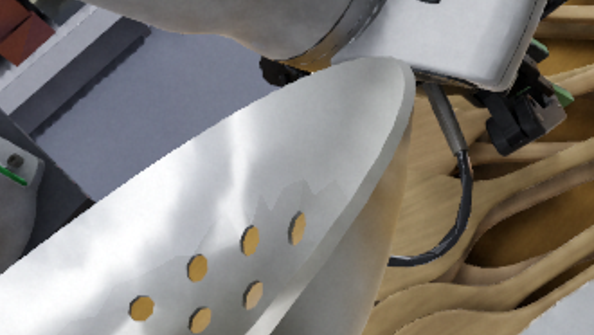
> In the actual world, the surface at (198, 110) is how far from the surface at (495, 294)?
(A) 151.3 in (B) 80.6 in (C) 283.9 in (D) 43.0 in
(D) 43.0 in
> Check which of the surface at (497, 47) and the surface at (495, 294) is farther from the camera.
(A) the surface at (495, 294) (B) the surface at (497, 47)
(A) the surface at (495, 294)
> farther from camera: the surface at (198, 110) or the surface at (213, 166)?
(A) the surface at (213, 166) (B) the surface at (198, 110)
(B) the surface at (198, 110)
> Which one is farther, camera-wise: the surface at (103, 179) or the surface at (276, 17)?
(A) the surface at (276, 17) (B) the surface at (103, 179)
(B) the surface at (103, 179)
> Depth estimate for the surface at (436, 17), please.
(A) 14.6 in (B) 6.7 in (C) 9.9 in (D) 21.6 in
(B) 6.7 in
